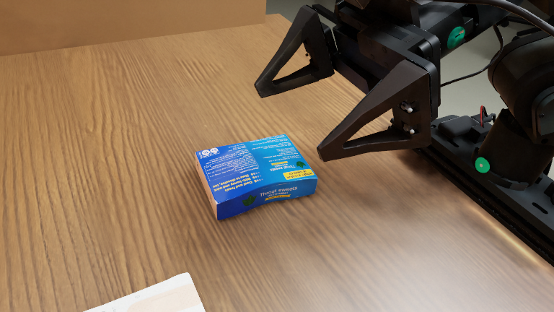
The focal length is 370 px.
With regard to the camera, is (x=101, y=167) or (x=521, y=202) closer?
(x=521, y=202)

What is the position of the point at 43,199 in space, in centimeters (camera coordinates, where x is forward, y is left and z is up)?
(37.4, 23.5, -4.4)

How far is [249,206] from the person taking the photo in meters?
0.378

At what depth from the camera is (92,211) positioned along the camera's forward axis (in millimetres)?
368

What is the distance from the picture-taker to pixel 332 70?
347 millimetres

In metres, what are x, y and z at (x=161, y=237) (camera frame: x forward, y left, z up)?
(0.352, 0.109, -0.077)

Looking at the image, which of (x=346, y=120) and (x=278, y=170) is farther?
(x=278, y=170)

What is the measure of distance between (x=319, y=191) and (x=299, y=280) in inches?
4.53

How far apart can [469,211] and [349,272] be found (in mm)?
170

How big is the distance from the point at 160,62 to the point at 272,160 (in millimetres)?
328

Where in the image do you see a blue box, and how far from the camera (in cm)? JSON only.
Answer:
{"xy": [265, 170], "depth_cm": 38.6}

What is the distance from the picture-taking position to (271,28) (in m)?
0.768

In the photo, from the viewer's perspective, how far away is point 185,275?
0.940 feet

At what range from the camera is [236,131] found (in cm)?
48.9

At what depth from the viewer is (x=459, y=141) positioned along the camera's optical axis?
44.1 cm

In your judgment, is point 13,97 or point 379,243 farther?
point 13,97

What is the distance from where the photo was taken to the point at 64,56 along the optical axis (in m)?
0.603
